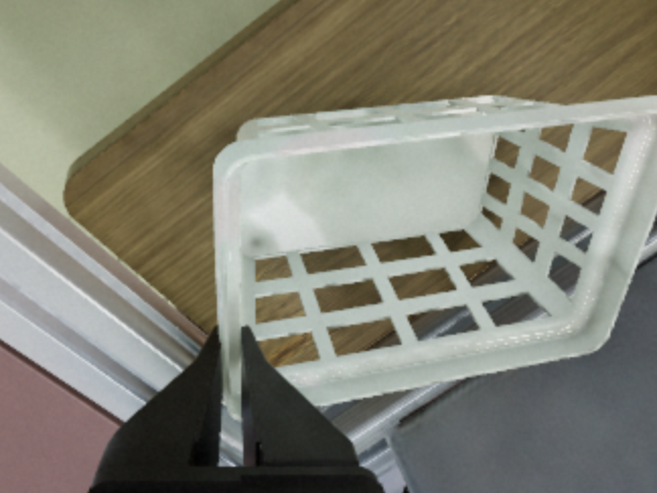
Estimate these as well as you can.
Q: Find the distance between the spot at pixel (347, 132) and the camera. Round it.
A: 0.17m
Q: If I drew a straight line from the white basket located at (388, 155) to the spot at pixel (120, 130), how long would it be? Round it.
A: 0.11m
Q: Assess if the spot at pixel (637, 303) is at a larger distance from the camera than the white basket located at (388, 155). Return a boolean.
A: true
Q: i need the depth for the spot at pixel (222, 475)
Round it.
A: 0.13m
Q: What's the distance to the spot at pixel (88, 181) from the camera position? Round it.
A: 0.24m
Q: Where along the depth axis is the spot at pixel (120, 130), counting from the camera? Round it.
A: 0.24m
